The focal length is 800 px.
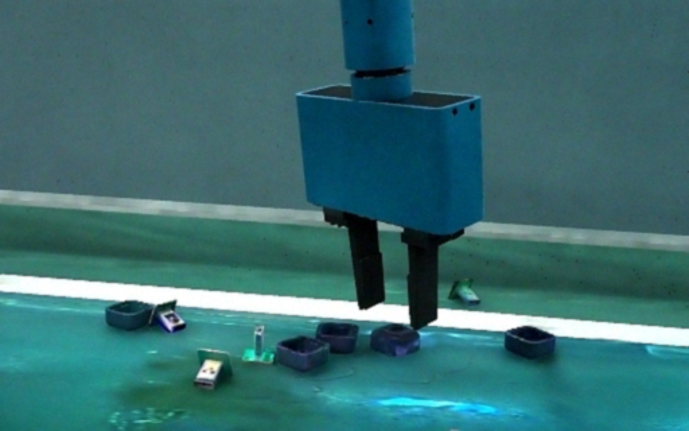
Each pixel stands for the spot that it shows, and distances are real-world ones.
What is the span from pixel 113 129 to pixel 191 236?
0.811ft

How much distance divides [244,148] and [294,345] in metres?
0.545

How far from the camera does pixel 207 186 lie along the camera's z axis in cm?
109.3

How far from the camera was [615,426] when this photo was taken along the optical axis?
1.608ft

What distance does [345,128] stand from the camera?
0.551m

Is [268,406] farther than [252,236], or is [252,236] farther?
[252,236]

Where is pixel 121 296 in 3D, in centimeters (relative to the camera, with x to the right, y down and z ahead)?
(-19.2, 7.0, 68.4)

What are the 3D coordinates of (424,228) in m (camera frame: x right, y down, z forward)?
(0.052, 0.008, 0.521)

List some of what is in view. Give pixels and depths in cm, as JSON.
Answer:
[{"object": "white rail", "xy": [295, 306], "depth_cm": 67.9}, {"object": "dark square housing", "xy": [390, 338], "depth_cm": 58.6}]

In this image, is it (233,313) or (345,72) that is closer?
(233,313)

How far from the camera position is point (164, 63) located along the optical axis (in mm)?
1068

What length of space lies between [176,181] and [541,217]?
495 mm

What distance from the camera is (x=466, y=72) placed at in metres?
1.019

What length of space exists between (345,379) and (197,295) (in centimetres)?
20.5

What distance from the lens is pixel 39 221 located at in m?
0.988

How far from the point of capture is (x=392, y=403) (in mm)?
509

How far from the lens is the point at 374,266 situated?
60.8 centimetres

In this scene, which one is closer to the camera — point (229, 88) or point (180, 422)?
point (180, 422)
